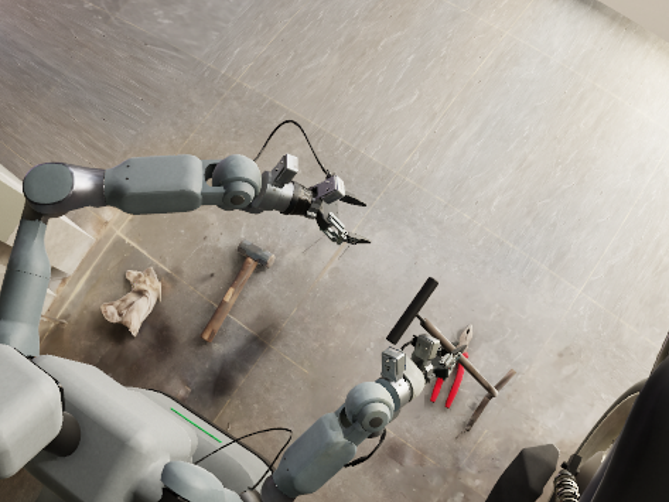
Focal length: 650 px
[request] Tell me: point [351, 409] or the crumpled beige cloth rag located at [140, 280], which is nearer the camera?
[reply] Point [351, 409]
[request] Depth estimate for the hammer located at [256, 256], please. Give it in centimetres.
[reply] 181.3 cm
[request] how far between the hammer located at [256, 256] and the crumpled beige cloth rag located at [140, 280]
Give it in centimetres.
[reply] 36.7 cm
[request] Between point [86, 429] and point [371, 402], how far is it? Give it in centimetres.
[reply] 52.2 cm
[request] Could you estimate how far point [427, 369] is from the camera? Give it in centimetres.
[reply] 129.5 cm
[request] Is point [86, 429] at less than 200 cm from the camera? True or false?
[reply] True
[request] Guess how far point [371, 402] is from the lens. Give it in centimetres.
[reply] 118.8 cm
